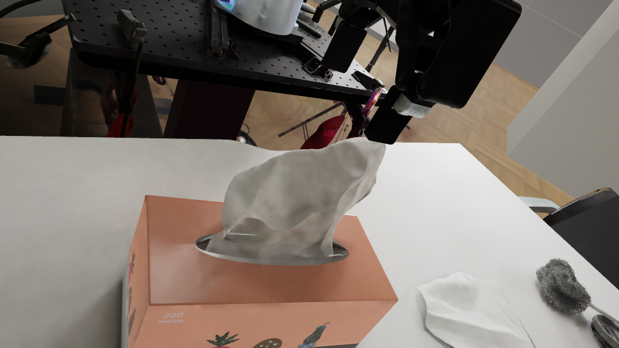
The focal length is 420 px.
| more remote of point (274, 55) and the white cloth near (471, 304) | point (274, 55) |
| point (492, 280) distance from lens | 728mm |
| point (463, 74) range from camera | 214mm |
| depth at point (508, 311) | 679mm |
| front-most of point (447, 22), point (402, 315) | point (447, 22) |
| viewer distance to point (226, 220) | 346mm |
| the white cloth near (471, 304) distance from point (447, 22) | 532mm |
